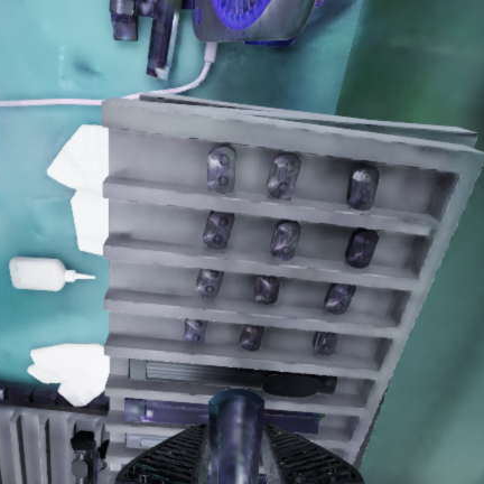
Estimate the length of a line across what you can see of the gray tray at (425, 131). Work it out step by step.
True span ≈ 18.2 cm
Edge pixels: (144, 92), (477, 139)
Apparent span = √((477 − 144)² + (139 − 92)²) = 336 px
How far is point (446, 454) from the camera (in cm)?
57.4
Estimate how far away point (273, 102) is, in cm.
35.6
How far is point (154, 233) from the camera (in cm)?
20.1
